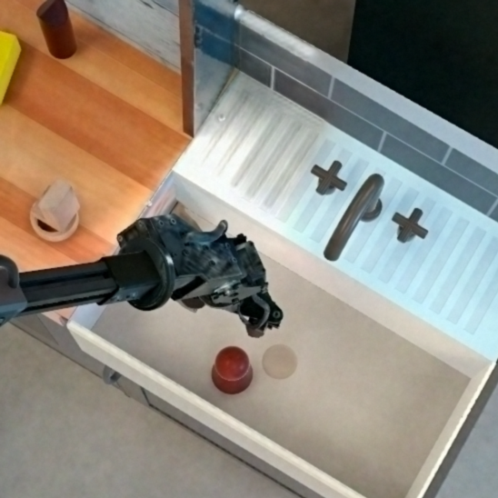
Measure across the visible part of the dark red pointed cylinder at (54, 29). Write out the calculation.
Physical size ≈ 2.6 cm
Opposite edges: (42, 33), (71, 25)
Size in the image = √((71 - 42)² + (33 - 25)²) = 30 px
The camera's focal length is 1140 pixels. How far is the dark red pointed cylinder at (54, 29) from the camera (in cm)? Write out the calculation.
Distance = focal length · physical size / size in the image = 1140 · 2.6 / 30 = 98.8 cm
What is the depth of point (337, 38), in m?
1.68
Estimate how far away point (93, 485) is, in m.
1.47
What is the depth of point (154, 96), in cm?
104.8
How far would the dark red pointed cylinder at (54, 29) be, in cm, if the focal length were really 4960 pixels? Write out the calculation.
Distance = focal length · physical size / size in the image = 4960 · 2.6 / 30 = 429.9 cm
